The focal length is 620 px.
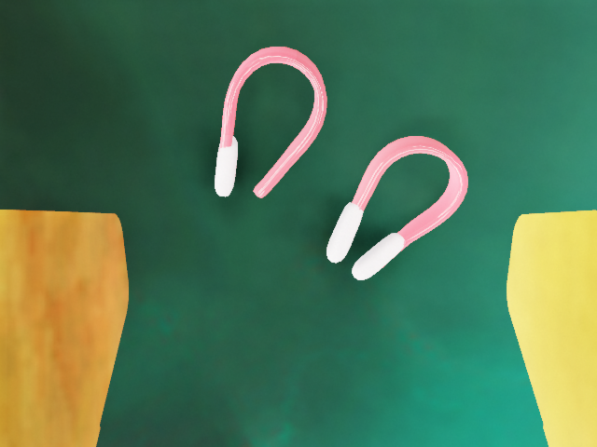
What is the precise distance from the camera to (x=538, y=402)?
0.081 metres

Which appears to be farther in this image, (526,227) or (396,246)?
(396,246)

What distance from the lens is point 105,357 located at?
0.269 feet

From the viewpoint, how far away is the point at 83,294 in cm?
7.3

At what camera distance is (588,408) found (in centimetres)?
6.6

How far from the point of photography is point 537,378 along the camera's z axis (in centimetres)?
8.1

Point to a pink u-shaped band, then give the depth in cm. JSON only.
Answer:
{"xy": [361, 200], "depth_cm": 14.9}

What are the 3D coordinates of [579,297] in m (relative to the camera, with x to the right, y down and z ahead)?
(0.031, 0.008, 0.068)

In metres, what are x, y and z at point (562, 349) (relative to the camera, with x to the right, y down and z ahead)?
(0.031, 0.015, 0.073)

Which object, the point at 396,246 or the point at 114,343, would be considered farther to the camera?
the point at 396,246

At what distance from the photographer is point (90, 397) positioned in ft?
0.246

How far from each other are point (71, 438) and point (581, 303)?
5.8 cm

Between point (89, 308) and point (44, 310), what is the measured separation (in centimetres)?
1.4

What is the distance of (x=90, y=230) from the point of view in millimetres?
76

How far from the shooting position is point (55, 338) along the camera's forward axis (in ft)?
0.209

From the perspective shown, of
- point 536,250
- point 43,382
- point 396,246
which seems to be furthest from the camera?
point 396,246

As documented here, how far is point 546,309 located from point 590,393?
0.58 inches

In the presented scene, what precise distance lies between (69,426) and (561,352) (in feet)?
0.187
